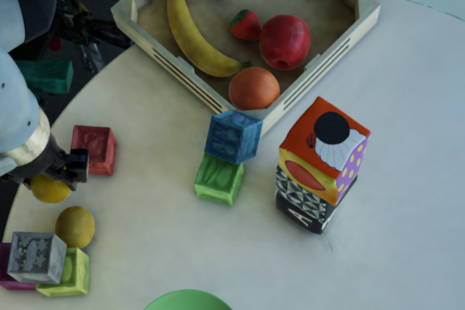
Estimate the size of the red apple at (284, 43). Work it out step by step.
Physical size ≈ 8.2 cm
Edge pixels: (284, 14), (284, 69)
Size in the image = 69 - 14 = 55 px
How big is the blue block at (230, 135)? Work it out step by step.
Physical size ≈ 7.5 cm
Edge pixels: (208, 131), (258, 142)
Size in the image = sqrt((258 - 208)^2 + (142 - 131)^2) = 51 px
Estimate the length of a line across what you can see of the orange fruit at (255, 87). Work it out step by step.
Physical size ≈ 7.2 cm
Edge pixels: (228, 90), (278, 86)
Size in the image = sqrt((278 - 228)^2 + (90 - 86)^2) = 50 px
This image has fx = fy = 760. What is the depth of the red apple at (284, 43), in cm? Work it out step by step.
Distance = focal length * physical size / size in the image = 760 * 8.2 / 55 = 113.3 cm
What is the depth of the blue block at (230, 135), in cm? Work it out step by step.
Distance = focal length * physical size / size in the image = 760 * 7.5 / 51 = 111.8 cm
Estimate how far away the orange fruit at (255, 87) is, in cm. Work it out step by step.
Distance = focal length * physical size / size in the image = 760 * 7.2 / 50 = 109.4 cm
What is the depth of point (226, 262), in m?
1.061
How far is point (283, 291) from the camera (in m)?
1.042
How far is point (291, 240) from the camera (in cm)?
106.7
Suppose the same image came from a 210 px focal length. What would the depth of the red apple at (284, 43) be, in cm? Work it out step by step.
Distance = focal length * physical size / size in the image = 210 * 8.2 / 55 = 31.3 cm
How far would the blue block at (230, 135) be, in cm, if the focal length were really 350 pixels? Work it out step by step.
Distance = focal length * physical size / size in the image = 350 * 7.5 / 51 = 51.5 cm
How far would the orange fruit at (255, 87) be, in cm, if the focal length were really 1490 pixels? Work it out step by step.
Distance = focal length * physical size / size in the image = 1490 * 7.2 / 50 = 214.6 cm
